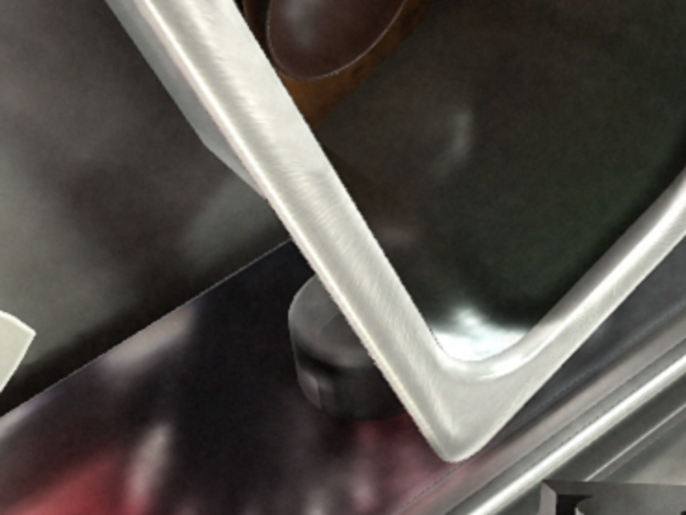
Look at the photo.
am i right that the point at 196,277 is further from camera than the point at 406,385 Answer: yes
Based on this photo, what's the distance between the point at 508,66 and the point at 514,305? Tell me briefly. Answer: The distance from the point at 508,66 to the point at 514,305 is 0.065 m.
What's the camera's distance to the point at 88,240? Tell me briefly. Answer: Along the camera's viewing axis, the point at 88,240 is 0.392 m out.
